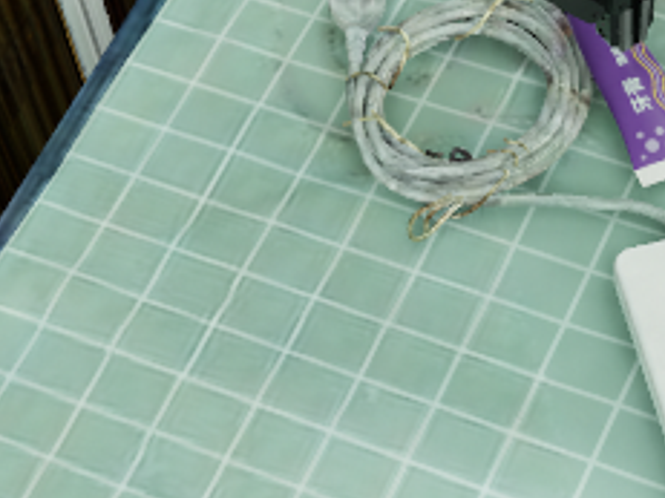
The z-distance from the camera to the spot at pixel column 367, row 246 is 121 centimetres.
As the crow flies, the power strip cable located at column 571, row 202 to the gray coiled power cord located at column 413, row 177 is 10 centimetres.
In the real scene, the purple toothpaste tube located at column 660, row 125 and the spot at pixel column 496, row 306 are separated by 16 centimetres, point to point.
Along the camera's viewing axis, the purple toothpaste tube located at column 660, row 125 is 121 centimetres out.
